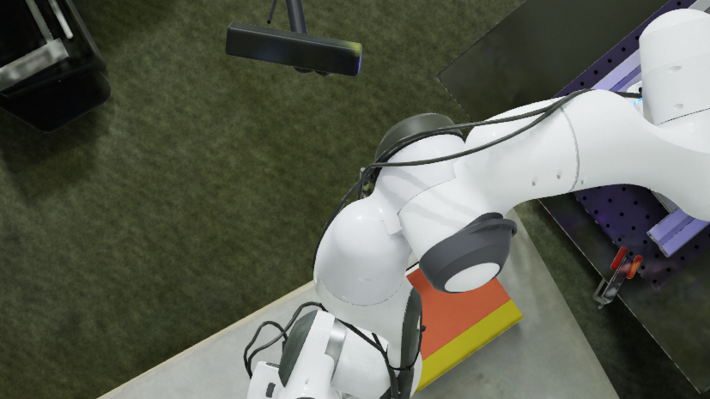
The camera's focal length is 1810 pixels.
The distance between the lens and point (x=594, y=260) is 8.4 feet.
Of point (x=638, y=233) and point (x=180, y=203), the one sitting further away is point (x=180, y=203).
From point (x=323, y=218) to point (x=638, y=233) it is 3.0 feet.
